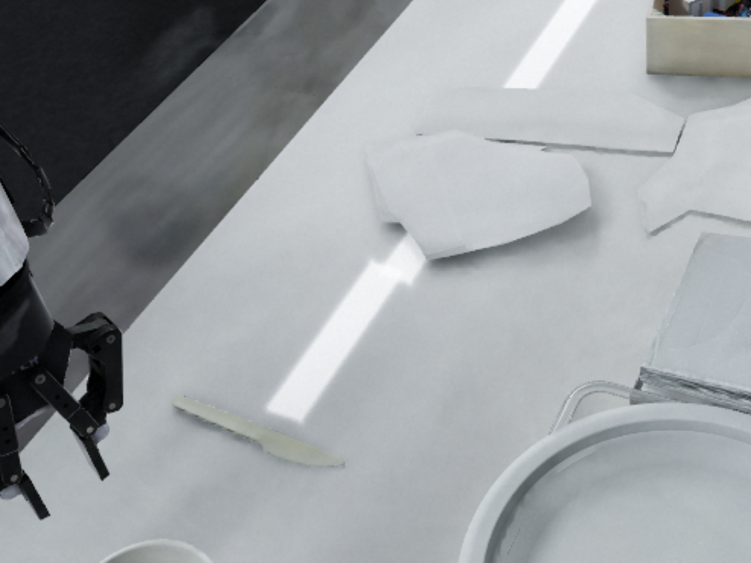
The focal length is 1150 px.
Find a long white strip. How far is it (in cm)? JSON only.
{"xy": [624, 127], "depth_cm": 103.1}
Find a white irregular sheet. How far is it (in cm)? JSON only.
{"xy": [517, 198], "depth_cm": 95.4}
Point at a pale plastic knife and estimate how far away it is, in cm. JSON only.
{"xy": [221, 419], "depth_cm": 83.8}
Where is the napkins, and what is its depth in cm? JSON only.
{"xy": [739, 309], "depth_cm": 68.8}
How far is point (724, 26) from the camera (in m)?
1.035
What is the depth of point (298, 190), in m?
1.030
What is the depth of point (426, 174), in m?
0.998
